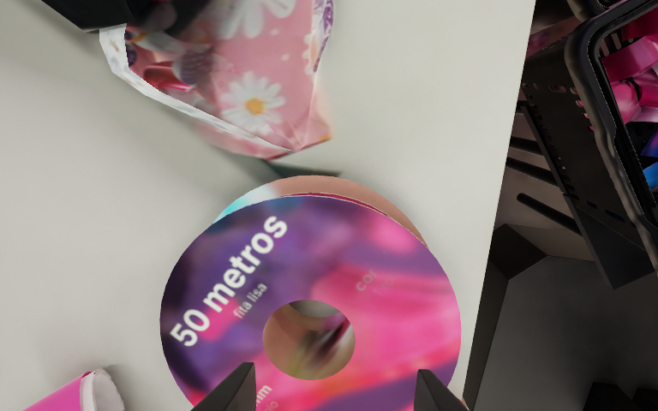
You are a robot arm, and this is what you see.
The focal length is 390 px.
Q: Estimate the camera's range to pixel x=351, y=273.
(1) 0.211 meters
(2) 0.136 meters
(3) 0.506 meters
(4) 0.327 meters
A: 2
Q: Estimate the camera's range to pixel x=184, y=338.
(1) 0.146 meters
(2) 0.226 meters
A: 1
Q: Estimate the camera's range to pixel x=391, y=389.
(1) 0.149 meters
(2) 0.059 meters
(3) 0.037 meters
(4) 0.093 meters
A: 1
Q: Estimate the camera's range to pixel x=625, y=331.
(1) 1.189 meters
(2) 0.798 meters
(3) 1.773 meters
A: 2
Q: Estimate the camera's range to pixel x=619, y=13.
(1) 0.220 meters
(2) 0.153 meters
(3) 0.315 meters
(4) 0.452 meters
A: 3
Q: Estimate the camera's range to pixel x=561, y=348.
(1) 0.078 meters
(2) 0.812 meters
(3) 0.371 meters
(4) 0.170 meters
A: 2
